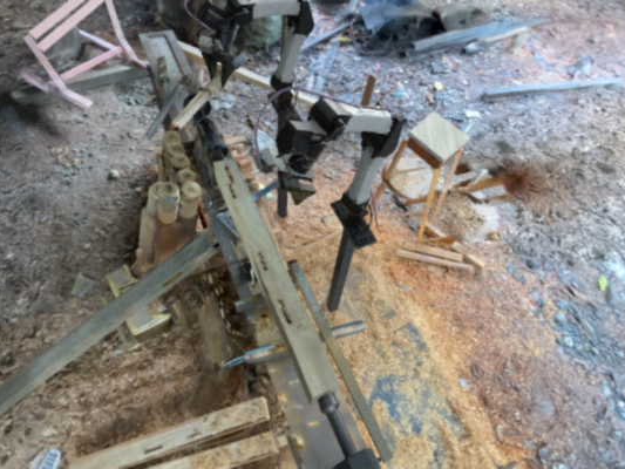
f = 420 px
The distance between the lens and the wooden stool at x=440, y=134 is 2.0 m.
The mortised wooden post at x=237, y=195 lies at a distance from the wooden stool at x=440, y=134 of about 1.2 m.
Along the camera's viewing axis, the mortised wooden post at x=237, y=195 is 1.3 m out.
